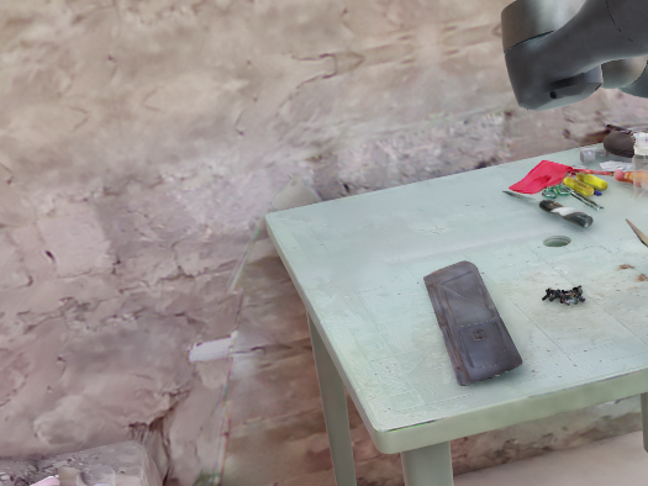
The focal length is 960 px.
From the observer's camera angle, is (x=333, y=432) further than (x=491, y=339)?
Yes

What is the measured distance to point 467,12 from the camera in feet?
5.997

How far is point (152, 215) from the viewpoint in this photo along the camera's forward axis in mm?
1818

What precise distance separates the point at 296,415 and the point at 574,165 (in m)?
0.763

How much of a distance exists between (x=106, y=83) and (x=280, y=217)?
409mm

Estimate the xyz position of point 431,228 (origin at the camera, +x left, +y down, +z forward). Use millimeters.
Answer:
(-184, -24, 1669)

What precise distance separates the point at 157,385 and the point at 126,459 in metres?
0.157

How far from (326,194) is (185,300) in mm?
347

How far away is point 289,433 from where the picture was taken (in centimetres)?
205.8

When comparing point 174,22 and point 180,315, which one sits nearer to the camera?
point 174,22

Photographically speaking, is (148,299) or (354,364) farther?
(148,299)

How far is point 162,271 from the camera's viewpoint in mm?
1860

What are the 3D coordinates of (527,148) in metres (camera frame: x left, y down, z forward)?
(-0.406, -0.189, 1.951)

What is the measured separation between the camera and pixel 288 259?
1.633m

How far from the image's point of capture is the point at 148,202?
1809 mm

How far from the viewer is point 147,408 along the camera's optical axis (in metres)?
1.949

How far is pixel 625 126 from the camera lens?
6.507ft
